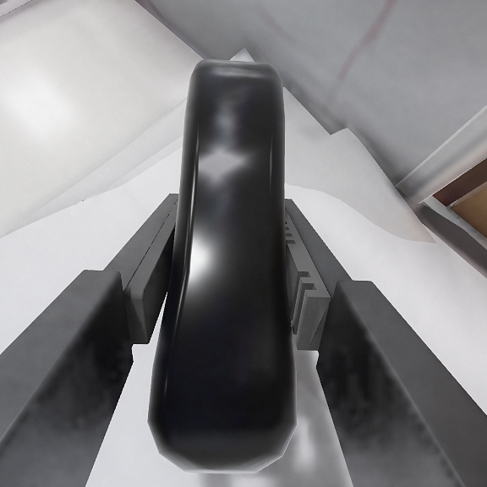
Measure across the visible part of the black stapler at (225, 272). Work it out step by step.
Real span ≈ 10.1 cm
Endpoints: (220, 473), (231, 60)
Apparent span = √((231 - 220)² + (473 - 60)²) = 413 px
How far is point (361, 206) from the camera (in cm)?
15.4
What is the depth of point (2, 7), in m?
0.217
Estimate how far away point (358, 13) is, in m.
0.120
